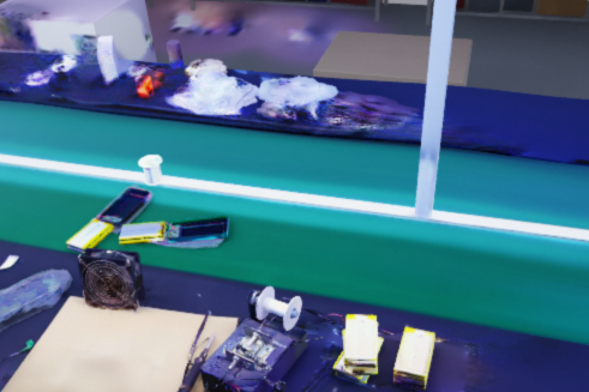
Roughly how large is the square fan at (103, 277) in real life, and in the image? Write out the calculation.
Real size ≈ 13.5 cm
Opposite edges: (80, 276), (142, 281)
Size in pixels = √((142 - 80)² + (281 - 276)²) = 62 px
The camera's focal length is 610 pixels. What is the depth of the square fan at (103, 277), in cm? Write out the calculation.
Depth = focal length · real size / size in pixels = 610 · 13.5 / 62 = 132.8 cm
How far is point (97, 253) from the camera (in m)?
1.340
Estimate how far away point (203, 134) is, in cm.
197.9
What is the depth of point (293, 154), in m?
1.861
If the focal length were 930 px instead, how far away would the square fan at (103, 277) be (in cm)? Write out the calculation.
Depth = focal length · real size / size in pixels = 930 · 13.5 / 62 = 202.5 cm
